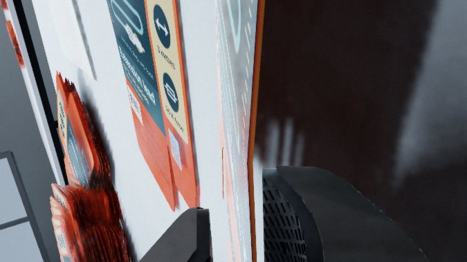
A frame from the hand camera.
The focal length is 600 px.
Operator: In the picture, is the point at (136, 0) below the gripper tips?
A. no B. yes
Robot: A
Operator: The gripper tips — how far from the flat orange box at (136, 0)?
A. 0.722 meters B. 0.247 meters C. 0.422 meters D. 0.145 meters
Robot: B
